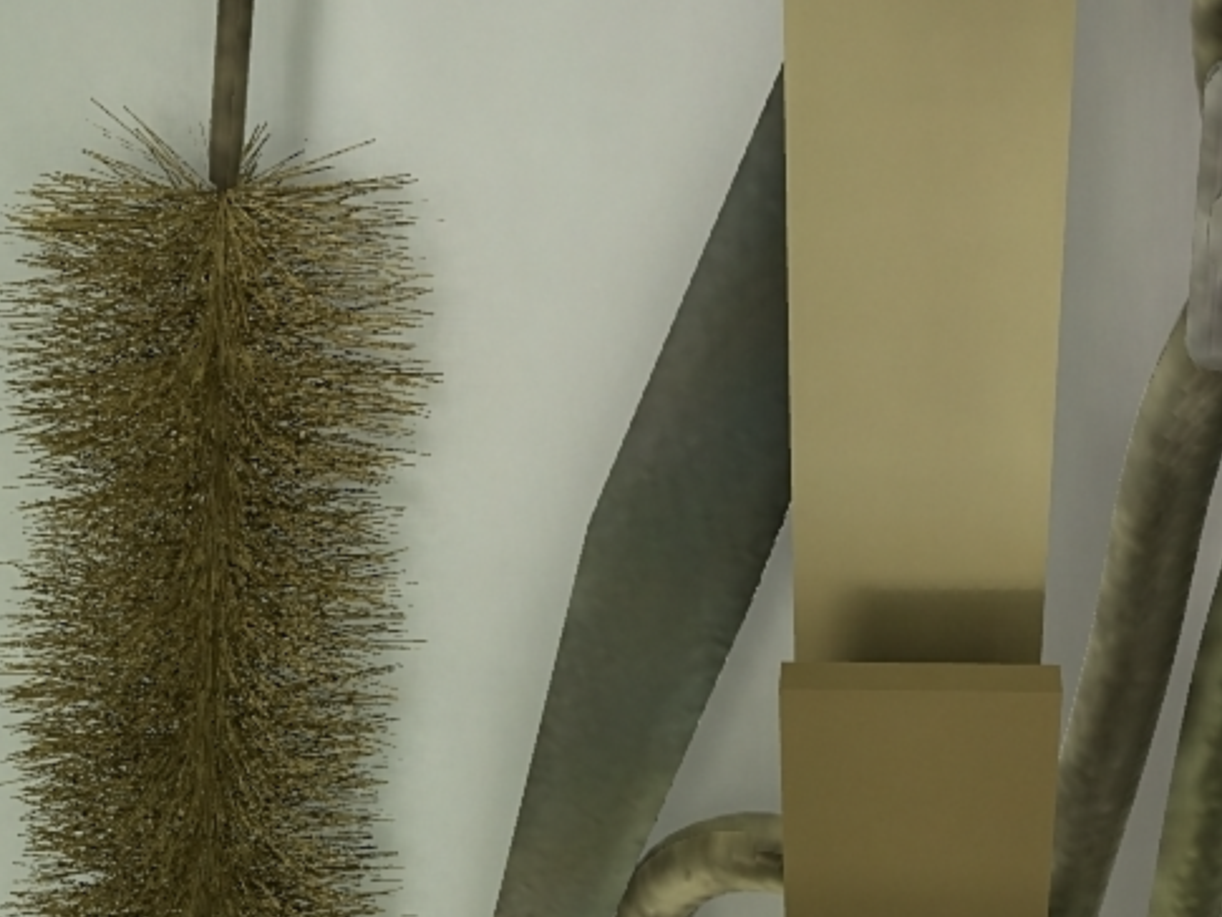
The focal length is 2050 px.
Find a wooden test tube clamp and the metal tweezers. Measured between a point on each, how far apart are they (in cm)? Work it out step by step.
Wooden test tube clamp: at (928, 119), depth ≈ 8.4 cm
Metal tweezers: at (616, 683), depth ≈ 12.7 cm
Offset in the image plane ≈ 3.3 cm
Depth offset = 12.7 - 8.4 = 4.3 cm
Distance = √(offset in the image plane² + depth offset²) = √(3.3² + 4.3²) = 5.4 cm
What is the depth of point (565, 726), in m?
0.130
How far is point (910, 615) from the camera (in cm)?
9.5
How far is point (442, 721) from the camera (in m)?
0.143
